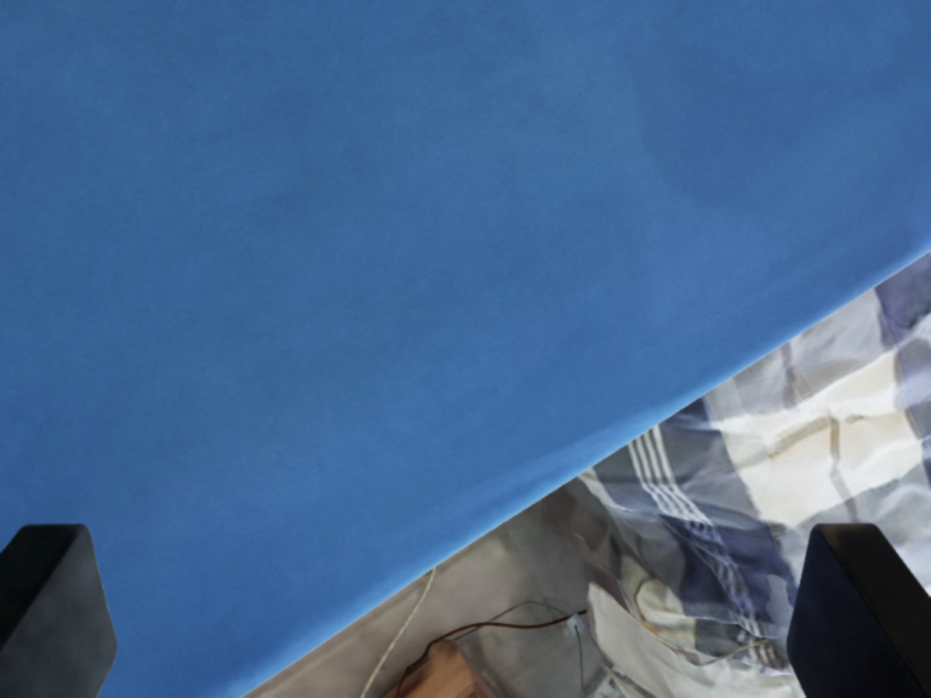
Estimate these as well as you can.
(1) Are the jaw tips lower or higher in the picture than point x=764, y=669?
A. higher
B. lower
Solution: A.
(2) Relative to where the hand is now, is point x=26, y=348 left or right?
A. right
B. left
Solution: B.
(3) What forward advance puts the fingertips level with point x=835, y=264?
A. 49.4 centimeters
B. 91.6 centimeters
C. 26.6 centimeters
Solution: C.
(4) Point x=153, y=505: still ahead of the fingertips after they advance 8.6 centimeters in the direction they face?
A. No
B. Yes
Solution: B.
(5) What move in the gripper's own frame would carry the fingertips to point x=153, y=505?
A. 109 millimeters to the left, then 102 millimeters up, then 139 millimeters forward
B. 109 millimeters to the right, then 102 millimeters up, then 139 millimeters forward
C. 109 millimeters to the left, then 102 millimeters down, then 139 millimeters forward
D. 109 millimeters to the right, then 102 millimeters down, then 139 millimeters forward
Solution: C.
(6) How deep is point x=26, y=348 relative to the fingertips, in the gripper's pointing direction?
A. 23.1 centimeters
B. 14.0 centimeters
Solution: B.
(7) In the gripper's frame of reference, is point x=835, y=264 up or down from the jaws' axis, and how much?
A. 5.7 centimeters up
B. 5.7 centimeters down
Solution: B.
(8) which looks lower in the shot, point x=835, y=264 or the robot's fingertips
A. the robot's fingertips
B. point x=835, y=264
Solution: A.
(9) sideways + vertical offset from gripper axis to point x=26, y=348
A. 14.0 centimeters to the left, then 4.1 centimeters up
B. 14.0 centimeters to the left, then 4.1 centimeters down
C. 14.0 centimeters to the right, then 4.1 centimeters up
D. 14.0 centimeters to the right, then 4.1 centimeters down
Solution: B.
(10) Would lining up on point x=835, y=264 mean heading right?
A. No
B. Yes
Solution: B.
